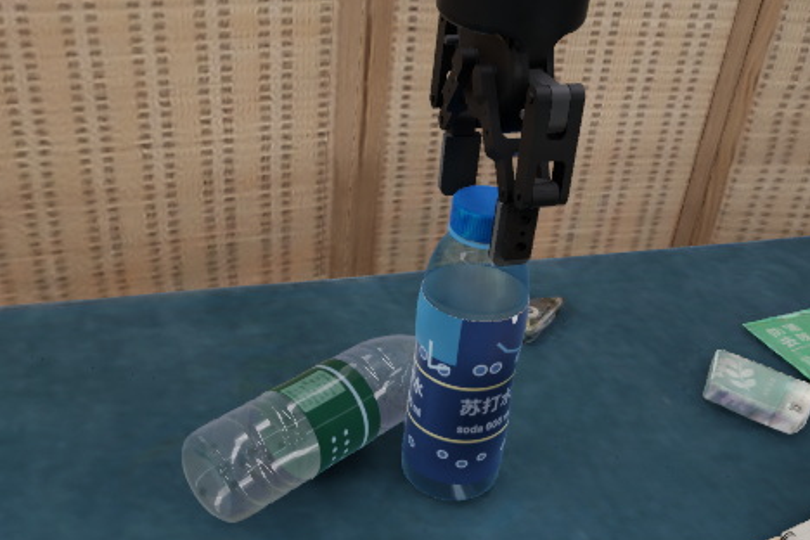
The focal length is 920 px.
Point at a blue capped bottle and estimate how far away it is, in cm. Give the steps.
Position in the image: (447, 437)
Edges: (413, 355), (515, 373)
Size in the image = sqrt((515 - 413)^2 + (373 - 355)^2) = 104 px
True size: about 6.4 cm
Distance = focal length * true size / size in the image = 920 * 6.4 / 104 = 56.6 cm
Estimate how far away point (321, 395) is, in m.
0.604
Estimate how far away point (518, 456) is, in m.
0.664
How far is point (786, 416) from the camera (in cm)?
69.7
